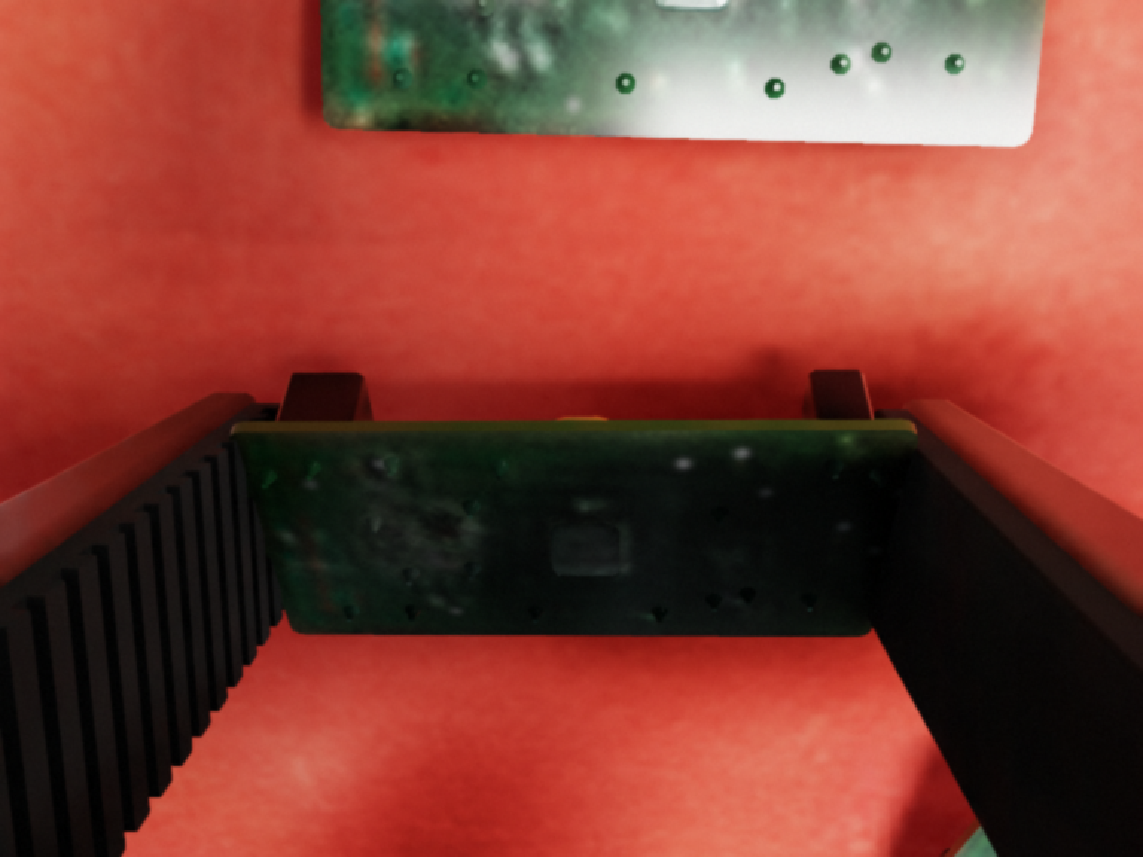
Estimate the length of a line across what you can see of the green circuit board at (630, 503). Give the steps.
Physical size ≈ 5.6 cm
Opposite edges: (254, 503), (898, 503)
Size in pixels = 898 − 254 = 644 px
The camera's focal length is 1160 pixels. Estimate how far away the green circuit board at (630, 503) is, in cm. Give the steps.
Distance from the camera = focal length × physical size / size in pixels = 1160 × 5.6 / 644 = 10.1 cm
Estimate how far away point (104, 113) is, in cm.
11.3
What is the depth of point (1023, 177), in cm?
11.2
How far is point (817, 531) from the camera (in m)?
0.103
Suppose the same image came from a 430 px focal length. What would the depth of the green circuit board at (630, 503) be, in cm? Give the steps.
Distance from the camera = focal length × physical size / size in pixels = 430 × 5.6 / 644 = 3.7 cm
